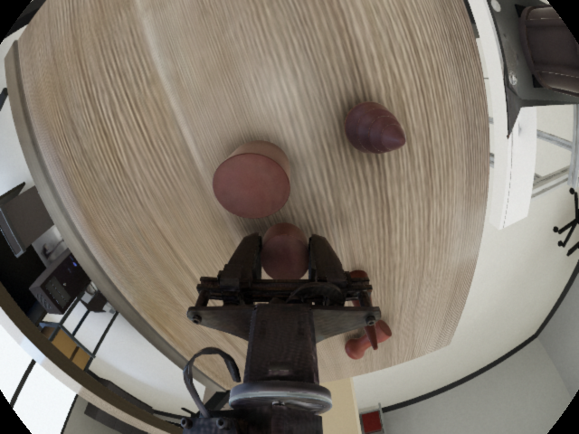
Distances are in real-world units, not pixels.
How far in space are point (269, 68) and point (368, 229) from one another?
0.451ft

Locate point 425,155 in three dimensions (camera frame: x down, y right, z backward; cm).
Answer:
(-4.6, 10.1, -14.7)

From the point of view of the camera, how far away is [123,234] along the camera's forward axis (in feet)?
0.591

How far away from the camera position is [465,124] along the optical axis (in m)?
0.133

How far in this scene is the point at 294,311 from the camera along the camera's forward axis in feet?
0.333

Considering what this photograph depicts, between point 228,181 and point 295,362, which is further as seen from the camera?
point 228,181

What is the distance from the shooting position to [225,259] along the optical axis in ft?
0.626

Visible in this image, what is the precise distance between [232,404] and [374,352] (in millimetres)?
276

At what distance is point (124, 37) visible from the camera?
0.102 meters

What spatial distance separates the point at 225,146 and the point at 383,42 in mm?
127

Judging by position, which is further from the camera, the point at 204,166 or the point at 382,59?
the point at 204,166

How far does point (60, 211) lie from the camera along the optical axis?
0.162 m

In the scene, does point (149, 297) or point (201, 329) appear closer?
point (149, 297)

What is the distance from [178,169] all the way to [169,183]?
0.014 metres

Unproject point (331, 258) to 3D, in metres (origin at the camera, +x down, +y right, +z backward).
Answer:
(0.025, 0.025, -0.136)

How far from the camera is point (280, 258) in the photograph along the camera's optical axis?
154 mm

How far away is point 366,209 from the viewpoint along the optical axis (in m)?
0.168

